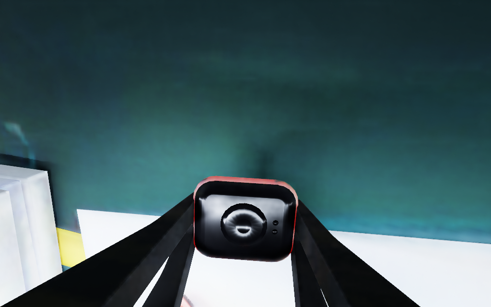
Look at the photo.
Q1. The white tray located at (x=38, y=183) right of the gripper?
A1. No

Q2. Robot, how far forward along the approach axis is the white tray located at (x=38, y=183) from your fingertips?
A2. 4.2 centimeters

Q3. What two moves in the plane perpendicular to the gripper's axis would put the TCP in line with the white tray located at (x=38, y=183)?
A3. Left by 15.3 centimeters, then down by 2.8 centimeters

